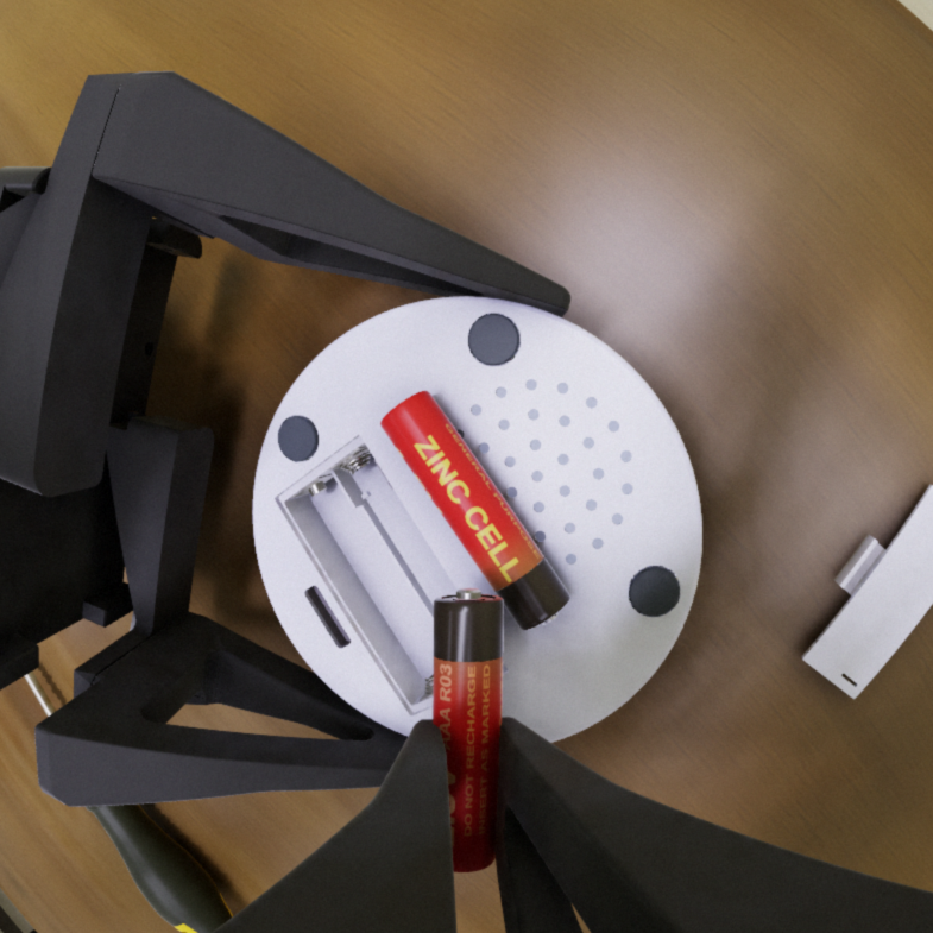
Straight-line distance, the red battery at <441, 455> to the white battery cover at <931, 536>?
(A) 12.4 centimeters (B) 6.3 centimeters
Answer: A
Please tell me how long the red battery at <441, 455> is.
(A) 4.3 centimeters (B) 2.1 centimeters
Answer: A
